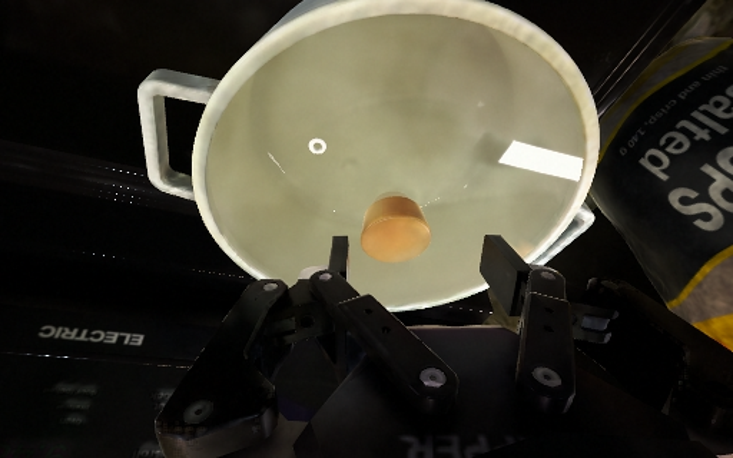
(1) What distance lies between the white pot seen at (153, 90) and the tips of the gripper? (Unit: mm) Number only.
Solution: 154
(2) Lateral offset direction of pixel (96, 255) relative to the TCP: left or right?
Solution: left
(3) How far ahead of the fingertips is pixel (96, 255), measured along the gripper's pointing direction? (Unit: mm) Number only.
Solution: 116
(4) Vertically, in the gripper's view, how far is pixel (96, 255) from the jaws' center line? (Unit: mm) Number only. Positive means down.
Solution: +60
(5) Which horizontal and vertical shift centers the end effector on pixel (16, 315)? (Unit: mm) Number only. Use signs: + is right and down.
Solution: -268, +70
(6) Which vertical adjustment, up or down in the camera picture, aims the jaws straight at pixel (591, 162)?
Solution: up
